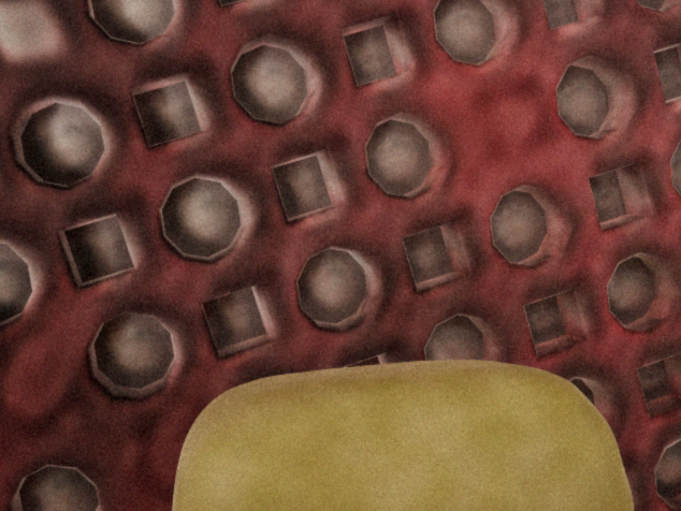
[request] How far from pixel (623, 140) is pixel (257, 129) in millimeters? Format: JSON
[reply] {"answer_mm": 59}
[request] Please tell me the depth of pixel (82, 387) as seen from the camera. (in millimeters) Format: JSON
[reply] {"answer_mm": 124}
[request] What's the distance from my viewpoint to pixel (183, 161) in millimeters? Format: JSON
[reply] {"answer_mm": 126}
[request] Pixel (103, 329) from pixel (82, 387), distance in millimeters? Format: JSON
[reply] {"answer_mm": 11}
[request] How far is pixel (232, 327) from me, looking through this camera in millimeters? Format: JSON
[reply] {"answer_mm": 136}
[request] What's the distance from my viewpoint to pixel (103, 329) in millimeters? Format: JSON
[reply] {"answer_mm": 132}
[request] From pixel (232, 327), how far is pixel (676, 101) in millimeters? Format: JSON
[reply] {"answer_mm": 81}
